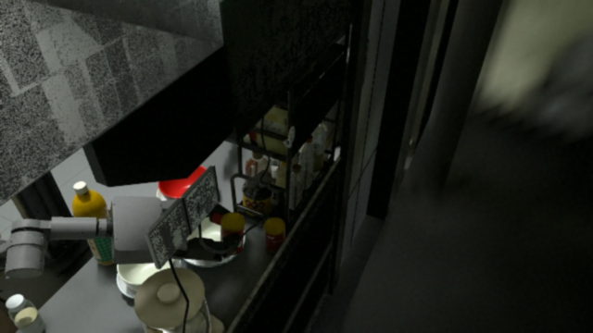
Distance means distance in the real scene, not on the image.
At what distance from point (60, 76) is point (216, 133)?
0.765 feet

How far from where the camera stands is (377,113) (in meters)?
1.93

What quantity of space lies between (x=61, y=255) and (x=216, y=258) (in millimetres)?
983

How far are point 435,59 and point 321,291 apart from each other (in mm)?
1494

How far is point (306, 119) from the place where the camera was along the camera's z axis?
45.25 inches

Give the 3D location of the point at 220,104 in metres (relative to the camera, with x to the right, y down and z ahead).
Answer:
(-0.120, -0.100, 0.693)

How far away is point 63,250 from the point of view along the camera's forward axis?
5.583 ft

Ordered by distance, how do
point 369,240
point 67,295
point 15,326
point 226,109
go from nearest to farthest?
point 226,109 → point 67,295 → point 15,326 → point 369,240

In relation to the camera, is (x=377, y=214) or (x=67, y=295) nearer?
(x=67, y=295)

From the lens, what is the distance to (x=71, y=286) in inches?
46.60

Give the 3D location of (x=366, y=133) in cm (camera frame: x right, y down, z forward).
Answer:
(29.5, -13.9, 183.1)

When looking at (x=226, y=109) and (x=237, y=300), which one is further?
(x=237, y=300)

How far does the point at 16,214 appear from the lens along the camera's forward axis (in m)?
2.47

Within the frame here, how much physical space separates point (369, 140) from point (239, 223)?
0.99 meters

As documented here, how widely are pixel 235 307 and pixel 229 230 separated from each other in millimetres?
219

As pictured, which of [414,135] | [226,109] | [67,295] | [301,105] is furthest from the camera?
[414,135]

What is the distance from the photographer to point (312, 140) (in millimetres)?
1354

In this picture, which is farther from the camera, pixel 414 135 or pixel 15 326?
pixel 414 135

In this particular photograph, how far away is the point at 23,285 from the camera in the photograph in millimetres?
1643

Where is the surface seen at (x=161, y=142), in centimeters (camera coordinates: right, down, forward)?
(-18.1, -3.2, 58.3)

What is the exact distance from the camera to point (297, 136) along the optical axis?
1127 millimetres

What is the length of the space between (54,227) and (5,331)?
128.3 cm

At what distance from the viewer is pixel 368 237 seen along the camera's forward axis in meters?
2.36
